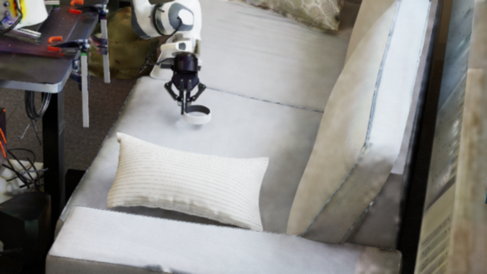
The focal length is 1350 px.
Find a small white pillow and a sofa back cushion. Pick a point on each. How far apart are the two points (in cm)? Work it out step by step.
Small white pillow: pixel (169, 181), depth: about 362.5 cm
Sofa back cushion: pixel (373, 108), depth: about 348.4 cm
Offset across the image: about 56.6 cm
Depth offset = 362.5 - 348.4 = 14.1 cm
Straight-line distance = sqrt(offset across the image^2 + depth offset^2) = sqrt(56.6^2 + 14.1^2) = 58.3 cm
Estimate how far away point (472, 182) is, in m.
3.292
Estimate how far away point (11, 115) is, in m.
4.849
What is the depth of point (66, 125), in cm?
489.3
